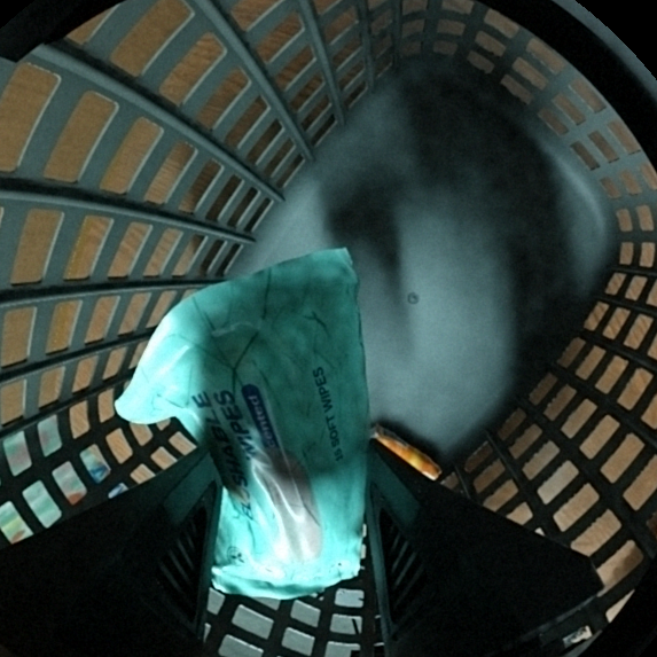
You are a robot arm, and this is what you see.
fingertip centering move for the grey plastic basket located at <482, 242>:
Right: 13.5 centimeters, up: 6.6 centimeters
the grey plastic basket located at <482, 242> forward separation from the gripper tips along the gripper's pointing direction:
12.9 centimeters
